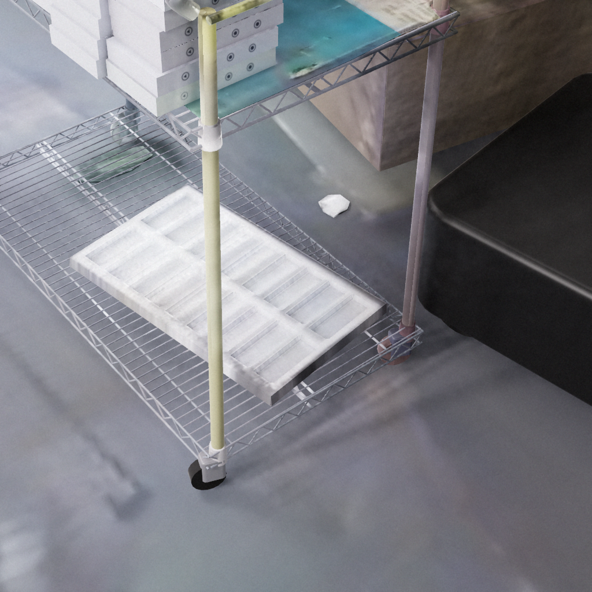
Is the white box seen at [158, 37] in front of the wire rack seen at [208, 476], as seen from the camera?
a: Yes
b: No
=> a
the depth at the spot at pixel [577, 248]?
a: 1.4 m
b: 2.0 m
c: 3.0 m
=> b
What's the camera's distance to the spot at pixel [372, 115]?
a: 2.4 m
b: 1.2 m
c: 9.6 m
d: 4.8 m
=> a
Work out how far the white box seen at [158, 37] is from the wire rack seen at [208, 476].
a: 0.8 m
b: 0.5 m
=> a
